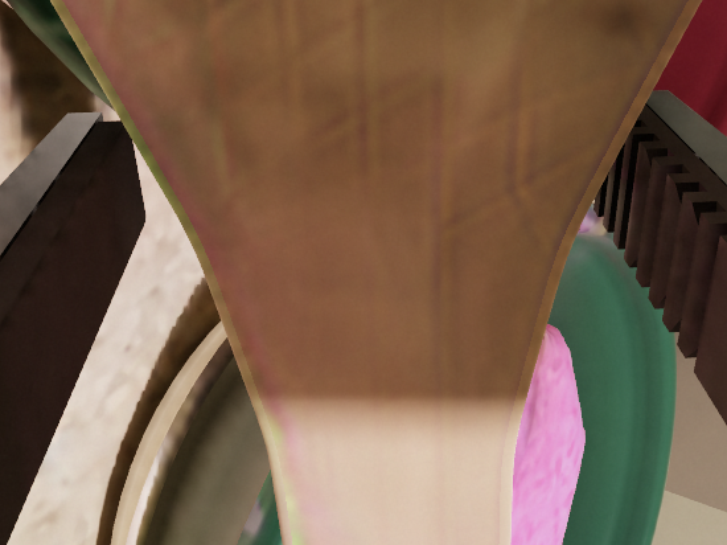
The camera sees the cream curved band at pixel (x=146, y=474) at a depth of 36.5 centimetres.
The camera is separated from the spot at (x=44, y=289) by 6.5 centimetres.
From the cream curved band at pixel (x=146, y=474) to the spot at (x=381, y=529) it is 28.4 centimetres.
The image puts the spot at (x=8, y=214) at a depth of 7.1 centimetres.
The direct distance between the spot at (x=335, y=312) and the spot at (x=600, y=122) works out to 3.1 centimetres.
